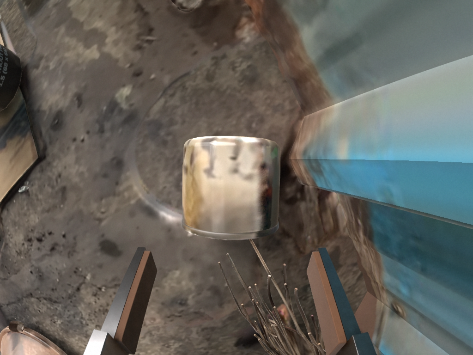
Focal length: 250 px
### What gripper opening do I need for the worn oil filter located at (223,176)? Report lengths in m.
0.060 meters, roughly.

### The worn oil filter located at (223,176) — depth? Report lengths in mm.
About 134 millimeters from the camera.

